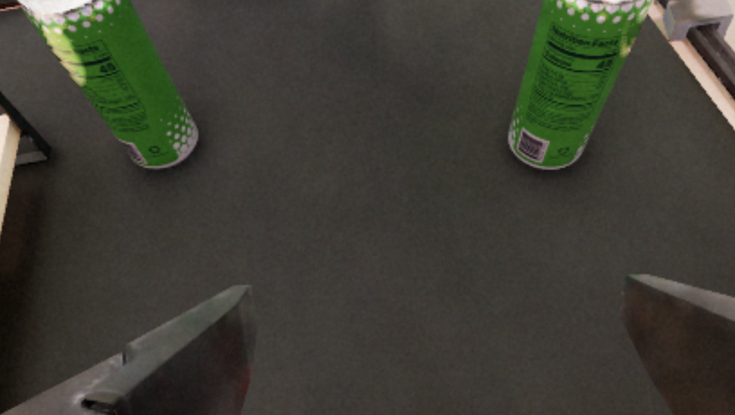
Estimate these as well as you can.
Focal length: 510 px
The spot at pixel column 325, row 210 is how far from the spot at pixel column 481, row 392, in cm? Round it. 16
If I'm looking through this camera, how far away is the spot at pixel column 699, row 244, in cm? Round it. 32
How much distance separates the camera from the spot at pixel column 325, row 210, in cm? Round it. 36
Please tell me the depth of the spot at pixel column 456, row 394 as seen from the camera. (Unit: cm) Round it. 28
